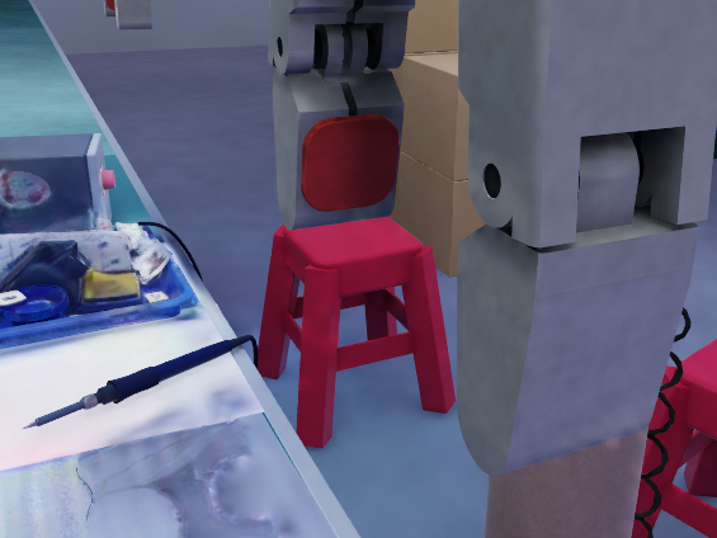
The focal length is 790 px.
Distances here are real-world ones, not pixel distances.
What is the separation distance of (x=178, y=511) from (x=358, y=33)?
47.9cm

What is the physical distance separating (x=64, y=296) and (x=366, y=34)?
71.7cm

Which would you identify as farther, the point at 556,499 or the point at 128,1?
the point at 128,1

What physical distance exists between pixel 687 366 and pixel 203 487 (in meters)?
1.006

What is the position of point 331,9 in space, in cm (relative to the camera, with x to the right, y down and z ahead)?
(-0.7, -7.3, 22.0)

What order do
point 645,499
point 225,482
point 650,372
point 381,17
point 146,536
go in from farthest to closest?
1. point 645,499
2. point 225,482
3. point 146,536
4. point 381,17
5. point 650,372

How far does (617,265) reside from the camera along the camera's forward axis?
0.429 ft

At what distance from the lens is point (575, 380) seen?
0.141 m

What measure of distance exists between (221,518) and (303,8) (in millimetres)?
478

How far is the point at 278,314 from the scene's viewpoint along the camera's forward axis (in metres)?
2.071

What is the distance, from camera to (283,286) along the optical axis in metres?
2.031

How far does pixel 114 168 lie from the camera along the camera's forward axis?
1.417 m

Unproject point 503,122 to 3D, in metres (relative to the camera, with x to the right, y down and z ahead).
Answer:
(0.023, -0.024, 0.125)

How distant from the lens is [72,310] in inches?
36.04

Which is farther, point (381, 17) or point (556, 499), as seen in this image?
point (556, 499)

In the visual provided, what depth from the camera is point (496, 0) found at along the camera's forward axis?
121mm

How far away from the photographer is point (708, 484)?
5.528 feet

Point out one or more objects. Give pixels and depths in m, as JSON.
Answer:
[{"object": "crumpled white sheet", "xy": [146, 260], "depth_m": 0.987}, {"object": "yellow sponge", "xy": [102, 284], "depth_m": 0.935}, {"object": "dark blue soldering iron", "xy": [131, 386], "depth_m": 0.747}]
